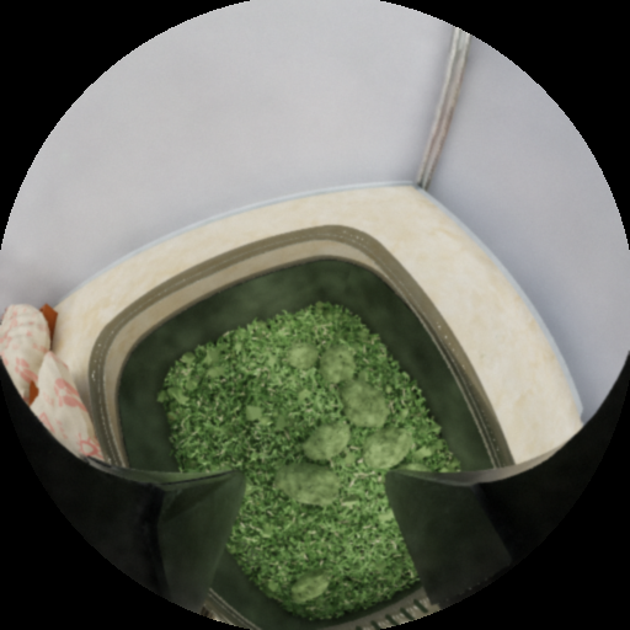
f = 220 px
To be aimed dead at the litter box at (321, 273), I should move in my camera view up.
To line the gripper up with pixel (517, 327), it should move 30.4 cm to the right and 2.6 cm up.
The distance separating the green cat litter at (267, 407) from the fingertips is 10.2 cm.
The approach depth from the fingertips to the litter box at (321, 273) is about 13.3 cm.
To point right at pixel (257, 286), the image-frame shift for the gripper is up.
